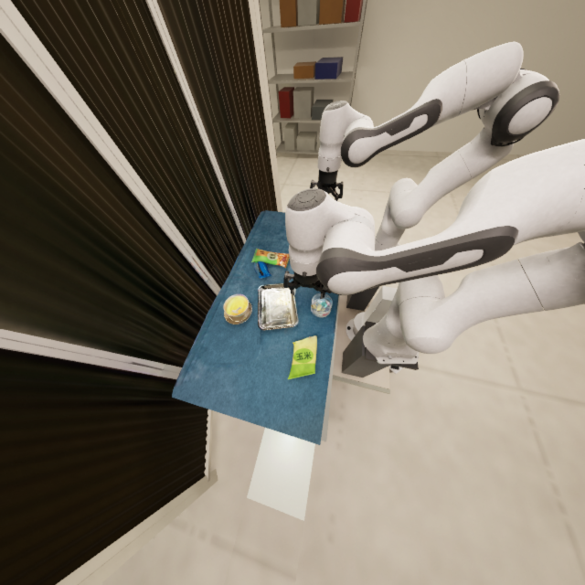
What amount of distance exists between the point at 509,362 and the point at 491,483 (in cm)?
83.1

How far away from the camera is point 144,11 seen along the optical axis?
1.996ft

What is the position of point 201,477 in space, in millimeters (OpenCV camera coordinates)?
(-508, 1033, 1008)

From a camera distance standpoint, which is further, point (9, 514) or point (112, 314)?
point (112, 314)

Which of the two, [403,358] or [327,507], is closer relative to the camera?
[403,358]

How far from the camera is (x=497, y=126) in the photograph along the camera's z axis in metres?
0.474

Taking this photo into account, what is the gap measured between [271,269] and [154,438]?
932 millimetres

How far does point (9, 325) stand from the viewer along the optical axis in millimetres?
422

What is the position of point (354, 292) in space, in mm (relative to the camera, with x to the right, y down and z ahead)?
(108, 1, 317)

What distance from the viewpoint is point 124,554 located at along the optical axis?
547mm

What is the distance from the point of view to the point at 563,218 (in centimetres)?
21.3

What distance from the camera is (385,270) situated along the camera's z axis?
0.893ft

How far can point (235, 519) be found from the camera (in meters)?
1.034

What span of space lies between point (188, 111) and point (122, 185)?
0.516 m

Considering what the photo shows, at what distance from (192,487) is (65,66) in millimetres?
1626

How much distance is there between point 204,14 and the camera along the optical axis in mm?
760

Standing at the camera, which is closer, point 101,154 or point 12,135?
point 12,135
